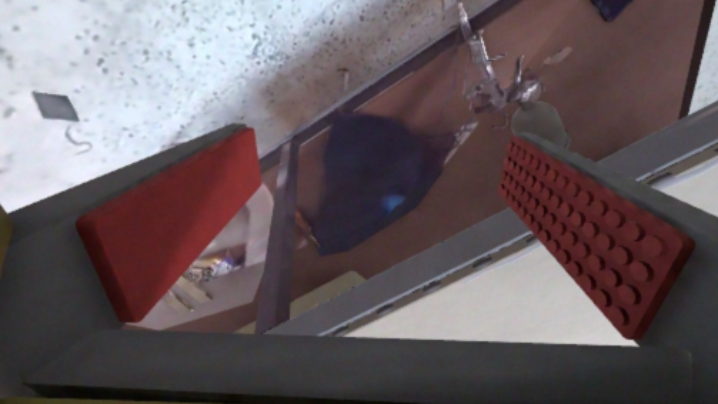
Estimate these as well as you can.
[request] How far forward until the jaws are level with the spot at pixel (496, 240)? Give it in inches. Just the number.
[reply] 3.0
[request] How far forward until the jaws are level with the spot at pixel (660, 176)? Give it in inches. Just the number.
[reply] 2.8
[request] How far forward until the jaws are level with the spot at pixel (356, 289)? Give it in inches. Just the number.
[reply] 3.5
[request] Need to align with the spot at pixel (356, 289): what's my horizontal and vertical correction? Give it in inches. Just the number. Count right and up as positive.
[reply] -0.8, -6.5
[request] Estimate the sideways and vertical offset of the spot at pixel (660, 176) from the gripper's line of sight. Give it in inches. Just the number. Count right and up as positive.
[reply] 7.6, -1.7
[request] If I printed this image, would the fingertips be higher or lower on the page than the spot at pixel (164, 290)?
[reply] higher
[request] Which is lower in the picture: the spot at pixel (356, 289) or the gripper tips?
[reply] the spot at pixel (356, 289)
